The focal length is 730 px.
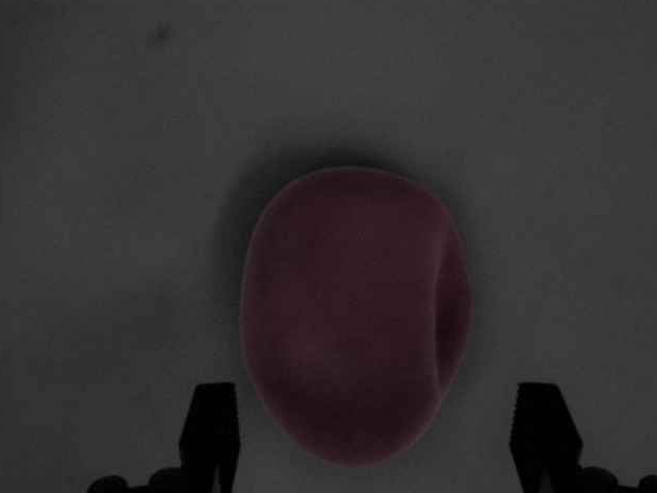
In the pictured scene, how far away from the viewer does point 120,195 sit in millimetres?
198

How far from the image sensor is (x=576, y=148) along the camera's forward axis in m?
0.21

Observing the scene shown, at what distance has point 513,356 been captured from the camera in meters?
0.21

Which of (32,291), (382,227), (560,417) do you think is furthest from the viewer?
(32,291)

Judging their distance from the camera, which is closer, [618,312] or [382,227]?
[382,227]

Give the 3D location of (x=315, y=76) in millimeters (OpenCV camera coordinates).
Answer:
(-4, -47, 201)

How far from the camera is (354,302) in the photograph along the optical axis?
0.517 feet

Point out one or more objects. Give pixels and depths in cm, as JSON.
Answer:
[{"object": "pink peach", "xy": [316, 261], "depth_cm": 16.1}]

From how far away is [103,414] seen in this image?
0.657ft

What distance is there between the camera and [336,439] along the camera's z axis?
164mm

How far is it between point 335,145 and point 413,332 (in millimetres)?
65

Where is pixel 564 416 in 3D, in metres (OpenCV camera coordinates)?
(0.046, 0.033, 0.142)

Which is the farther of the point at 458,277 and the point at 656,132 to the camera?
the point at 656,132

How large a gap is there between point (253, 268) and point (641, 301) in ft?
0.38

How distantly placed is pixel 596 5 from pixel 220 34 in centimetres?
10.6

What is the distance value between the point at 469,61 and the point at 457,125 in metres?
0.02

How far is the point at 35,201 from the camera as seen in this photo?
0.643 feet

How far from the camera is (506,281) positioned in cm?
20.9
